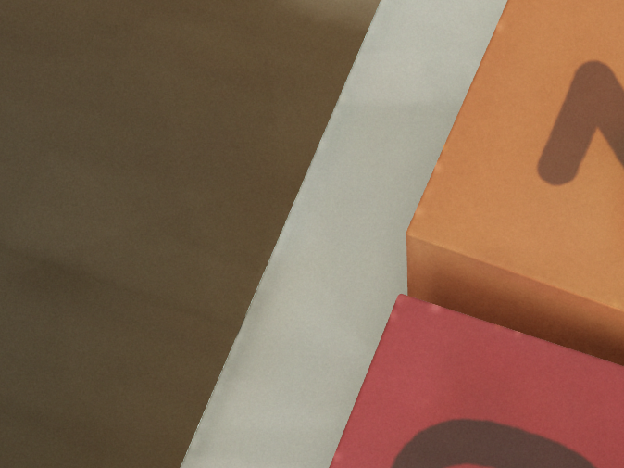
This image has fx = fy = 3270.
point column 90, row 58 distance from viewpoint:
1.37 m.
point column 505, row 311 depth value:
0.46 m.
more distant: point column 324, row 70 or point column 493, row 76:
Point column 324, row 70.
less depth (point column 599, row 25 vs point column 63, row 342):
Point column 599, row 25.
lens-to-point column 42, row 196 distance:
1.34 m.
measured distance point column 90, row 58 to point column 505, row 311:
0.92 m.
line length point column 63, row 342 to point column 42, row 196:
0.07 m.
